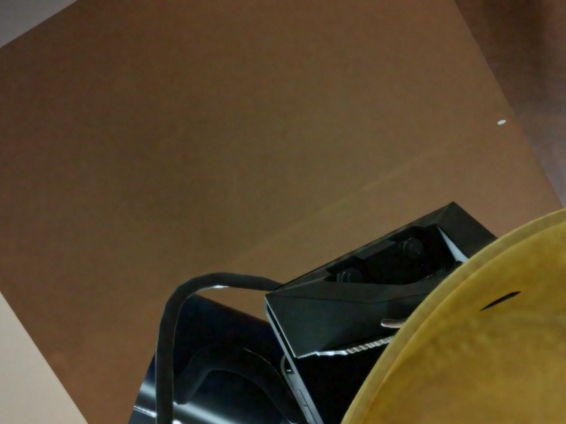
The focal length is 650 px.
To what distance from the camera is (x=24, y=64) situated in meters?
0.875

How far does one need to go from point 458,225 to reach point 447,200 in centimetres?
71.7

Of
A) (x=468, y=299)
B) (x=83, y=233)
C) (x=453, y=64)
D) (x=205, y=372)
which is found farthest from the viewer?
(x=83, y=233)

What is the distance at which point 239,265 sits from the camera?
0.910 m

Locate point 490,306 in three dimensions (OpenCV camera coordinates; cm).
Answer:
(4.0, 1.8, 12.5)

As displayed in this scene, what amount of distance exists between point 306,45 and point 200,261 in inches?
12.94

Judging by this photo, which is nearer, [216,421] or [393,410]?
[393,410]

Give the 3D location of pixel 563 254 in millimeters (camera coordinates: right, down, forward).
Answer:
(48, 7, 110)

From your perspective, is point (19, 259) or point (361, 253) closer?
point (361, 253)

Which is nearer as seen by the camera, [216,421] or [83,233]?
[216,421]

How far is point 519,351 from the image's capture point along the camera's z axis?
136 millimetres

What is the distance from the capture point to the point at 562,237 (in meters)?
0.102

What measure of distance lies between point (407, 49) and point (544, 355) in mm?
757

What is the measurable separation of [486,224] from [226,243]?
35.7 centimetres

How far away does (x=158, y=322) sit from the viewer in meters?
0.922

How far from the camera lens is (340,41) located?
2.794 feet

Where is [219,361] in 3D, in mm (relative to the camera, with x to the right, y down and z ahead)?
(-23, 55, 239)

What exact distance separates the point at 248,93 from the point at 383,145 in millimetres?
194

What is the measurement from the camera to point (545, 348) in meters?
0.137

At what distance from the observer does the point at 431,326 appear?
0.113 meters

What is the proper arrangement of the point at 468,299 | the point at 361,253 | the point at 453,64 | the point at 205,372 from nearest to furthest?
the point at 468,299
the point at 361,253
the point at 205,372
the point at 453,64

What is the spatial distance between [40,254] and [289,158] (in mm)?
371

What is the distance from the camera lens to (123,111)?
88.2cm
